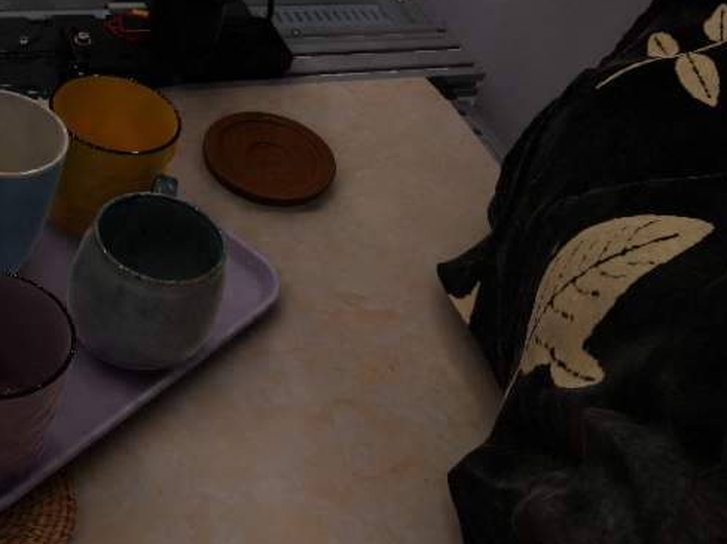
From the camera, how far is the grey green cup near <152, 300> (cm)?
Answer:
60.7 cm
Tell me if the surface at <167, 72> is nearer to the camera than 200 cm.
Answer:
yep
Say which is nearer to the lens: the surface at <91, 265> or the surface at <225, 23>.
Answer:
the surface at <91, 265>
